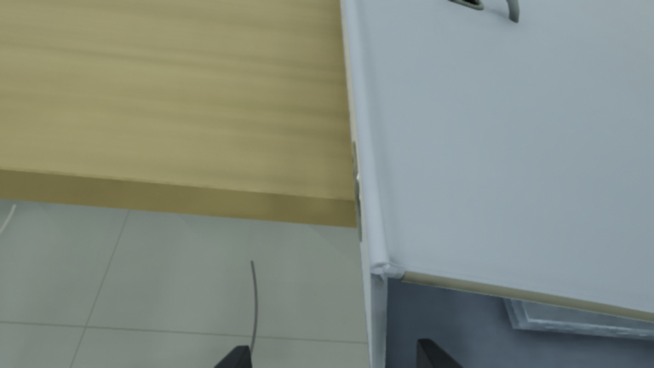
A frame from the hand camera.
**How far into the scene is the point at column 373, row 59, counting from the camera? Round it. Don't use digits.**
Fourteen centimetres.

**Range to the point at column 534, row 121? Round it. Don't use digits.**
Fourteen centimetres.

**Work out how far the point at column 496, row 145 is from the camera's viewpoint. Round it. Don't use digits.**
Twelve centimetres.

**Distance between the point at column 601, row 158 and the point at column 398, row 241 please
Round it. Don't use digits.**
Eight centimetres.

